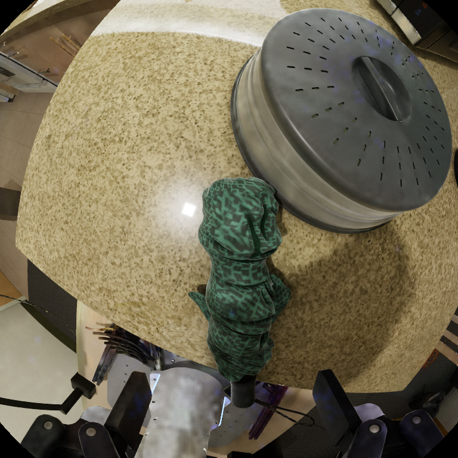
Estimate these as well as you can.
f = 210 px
Q1. If I want the fingers aimed exactly at the surface at (155,126), how do I shift them without going forward? Give it in millimeters.
A1. left 84 mm; up 182 mm

Q2. Where is the gray collapsible microwave cover at (374,160) left-right relative to the gripper fingers, and how far? Give it in millimeters.
A2. right 102 mm

Q3. How far in the gripper's pointing direction does the gray collapsible microwave cover at (374,160) lie beyond the fingertips? Give it in millimeters.
A3. 37 mm

Q4. vertical offset, wrist-cam image, gripper line to the gray collapsible microwave cover at (374,160)
Give it in millimeters.
A4. up 124 mm

Q5. to reach the surface at (327,357) do the jaws go right? Reply YES or NO.
A5. YES

Q6. Is the gap between the fingertips and the surface at (283,22) smaller than 600 mm? Reply YES or NO.
A6. YES

